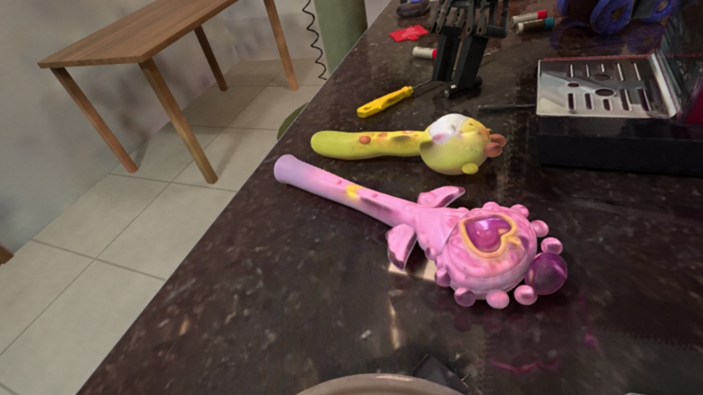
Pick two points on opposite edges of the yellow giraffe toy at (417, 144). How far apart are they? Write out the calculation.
Actual span ≈ 20.3 cm
Endpoints: (311, 144), (504, 144)
Apparent span = 504 - 311 = 193 px
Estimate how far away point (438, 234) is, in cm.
27.7
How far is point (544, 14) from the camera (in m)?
0.563
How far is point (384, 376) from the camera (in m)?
0.100
